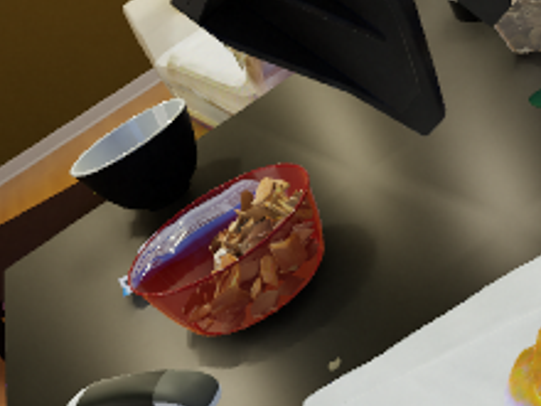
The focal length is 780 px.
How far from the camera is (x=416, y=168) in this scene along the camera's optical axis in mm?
491

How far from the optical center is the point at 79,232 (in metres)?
0.76

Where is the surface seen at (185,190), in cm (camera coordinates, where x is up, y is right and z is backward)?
(1.0, -7.4, -69.4)

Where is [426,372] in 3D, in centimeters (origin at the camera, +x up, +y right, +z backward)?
(-6.9, 6.4, -31.2)

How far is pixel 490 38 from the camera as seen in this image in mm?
619

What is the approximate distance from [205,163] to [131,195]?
101 millimetres

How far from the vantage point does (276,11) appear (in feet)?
0.78

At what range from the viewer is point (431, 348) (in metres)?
0.33

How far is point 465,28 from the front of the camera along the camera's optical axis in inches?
26.42

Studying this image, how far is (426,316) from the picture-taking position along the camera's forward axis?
354 mm

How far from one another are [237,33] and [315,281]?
0.740 feet

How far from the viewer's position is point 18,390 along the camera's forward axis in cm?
52.9

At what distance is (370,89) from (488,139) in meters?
0.25

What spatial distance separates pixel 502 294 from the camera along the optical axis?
12.86 inches

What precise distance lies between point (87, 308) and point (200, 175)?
179 millimetres

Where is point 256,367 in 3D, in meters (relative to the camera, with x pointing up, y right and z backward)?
(-0.084, -0.007, -0.394)

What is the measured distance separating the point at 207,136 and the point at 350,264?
16.08 inches
